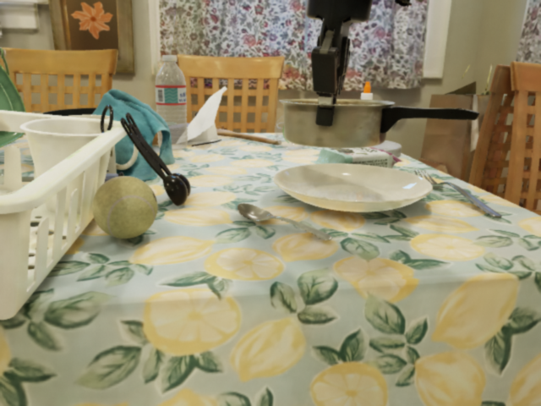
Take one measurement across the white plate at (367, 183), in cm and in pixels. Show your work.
Real size ≈ 20.8 cm
Edges: (274, 183), (430, 192)
Apparent size = sqrt((430 - 274)^2 + (192 - 183)^2) = 156 px
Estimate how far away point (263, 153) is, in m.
0.999
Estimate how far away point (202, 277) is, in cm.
42.7
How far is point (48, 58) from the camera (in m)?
1.687
